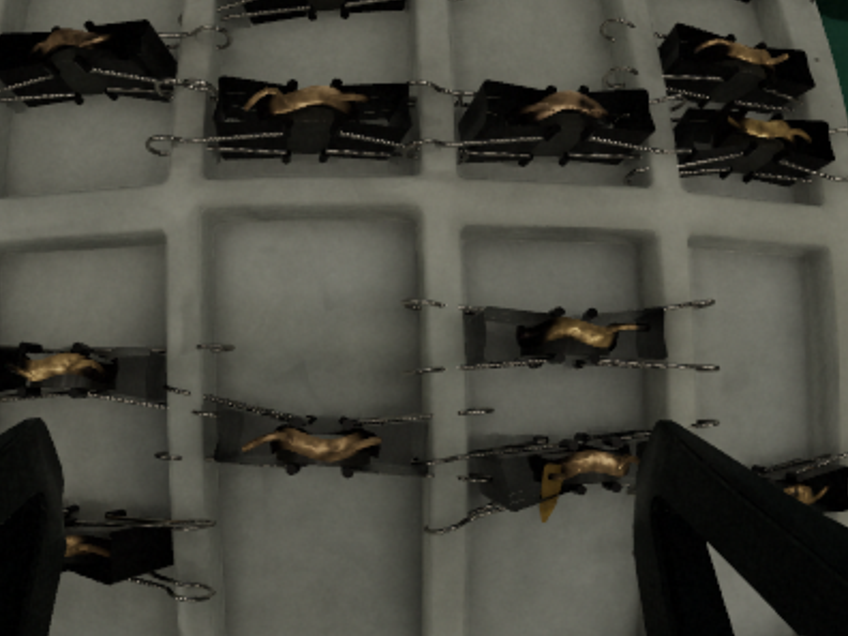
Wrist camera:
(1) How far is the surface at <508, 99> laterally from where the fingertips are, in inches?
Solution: right 2.7in
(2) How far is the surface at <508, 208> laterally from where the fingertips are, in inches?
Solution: right 2.6in
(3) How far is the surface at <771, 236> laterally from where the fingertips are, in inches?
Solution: right 7.7in
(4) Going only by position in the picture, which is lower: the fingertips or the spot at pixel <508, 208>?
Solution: the fingertips
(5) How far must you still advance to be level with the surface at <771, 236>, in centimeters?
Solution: 17.7cm
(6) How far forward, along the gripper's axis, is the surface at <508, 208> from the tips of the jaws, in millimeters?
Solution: 179mm
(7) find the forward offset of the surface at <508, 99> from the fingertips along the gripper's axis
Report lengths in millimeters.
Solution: 206mm
